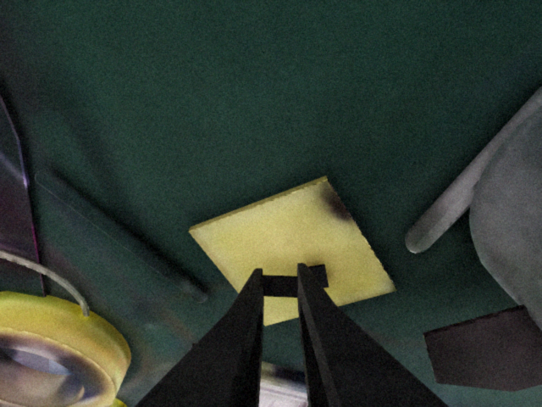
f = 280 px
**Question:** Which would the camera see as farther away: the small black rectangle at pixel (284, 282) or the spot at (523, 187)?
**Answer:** the small black rectangle at pixel (284, 282)

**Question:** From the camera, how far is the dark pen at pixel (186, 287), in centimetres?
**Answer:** 13.8 centimetres

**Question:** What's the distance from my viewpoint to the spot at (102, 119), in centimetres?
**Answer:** 10.3 centimetres

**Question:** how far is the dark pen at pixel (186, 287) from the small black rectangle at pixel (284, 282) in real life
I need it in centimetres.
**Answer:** 5.7 centimetres

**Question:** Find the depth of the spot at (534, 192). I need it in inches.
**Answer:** 3.0 inches

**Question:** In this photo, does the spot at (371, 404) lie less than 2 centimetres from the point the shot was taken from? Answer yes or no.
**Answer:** no

